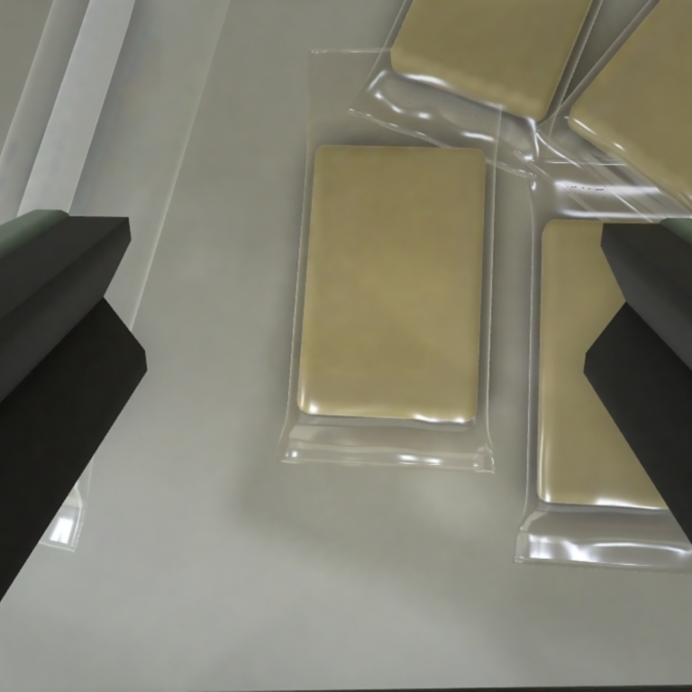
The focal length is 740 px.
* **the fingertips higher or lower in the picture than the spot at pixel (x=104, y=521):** Higher
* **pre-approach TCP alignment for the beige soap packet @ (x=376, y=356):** 0.0 in to the right; 0.9 in down
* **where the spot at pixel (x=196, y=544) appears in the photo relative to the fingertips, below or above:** Below
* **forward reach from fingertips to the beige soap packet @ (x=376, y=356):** 1.0 in
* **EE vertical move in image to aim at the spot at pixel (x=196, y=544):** Down
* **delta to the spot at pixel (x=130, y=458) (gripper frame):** 1.9 in to the left; 1.8 in down; 1.1 in forward
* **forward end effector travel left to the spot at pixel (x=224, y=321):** 1.6 in
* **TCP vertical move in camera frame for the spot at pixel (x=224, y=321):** Down
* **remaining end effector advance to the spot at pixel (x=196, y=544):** 0.7 in
